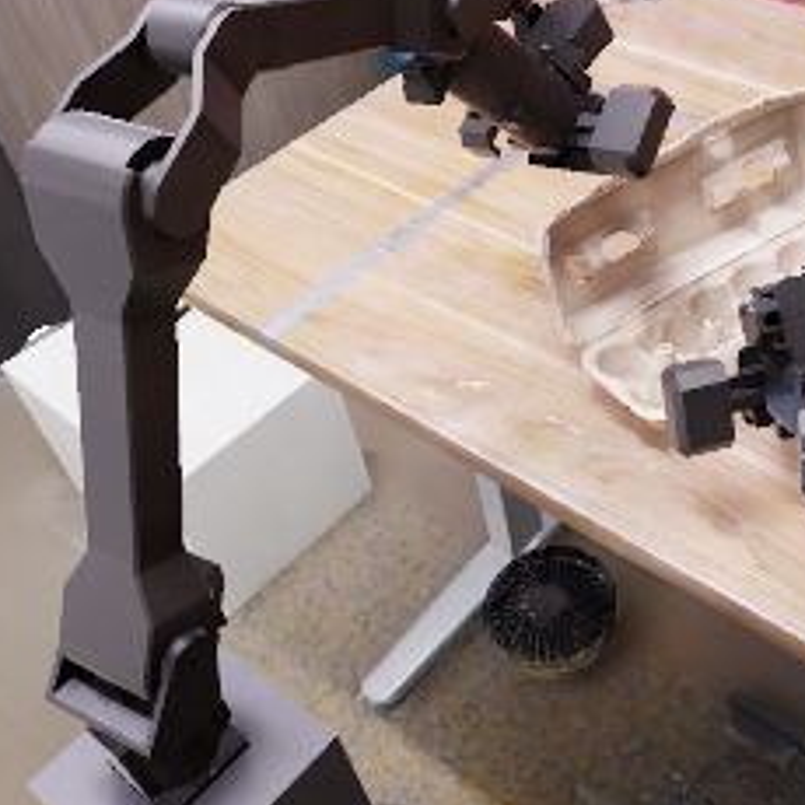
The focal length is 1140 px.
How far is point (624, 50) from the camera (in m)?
1.281
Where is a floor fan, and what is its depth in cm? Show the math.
Position in the image: (537, 621)
Opposite edges: (483, 612), (619, 612)
Apparent span = 619 - 483 = 136 px
Actual span ≈ 21.1 cm
Depth = focal length × actual span / apparent span = 1140 × 21.1 / 136 = 176.9 cm
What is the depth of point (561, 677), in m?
1.717
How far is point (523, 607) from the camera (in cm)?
171.9
